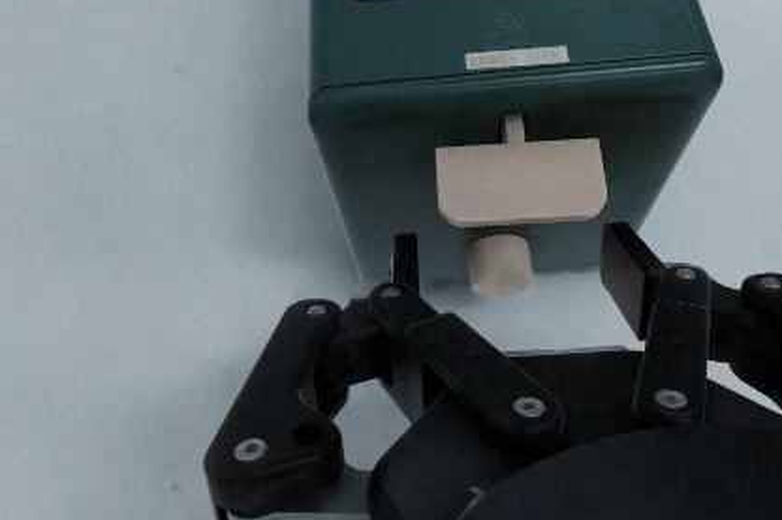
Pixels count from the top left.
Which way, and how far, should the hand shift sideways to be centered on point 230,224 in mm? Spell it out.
Left by one hundred thirty-four millimetres
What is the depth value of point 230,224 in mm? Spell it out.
Three hundred forty-nine millimetres
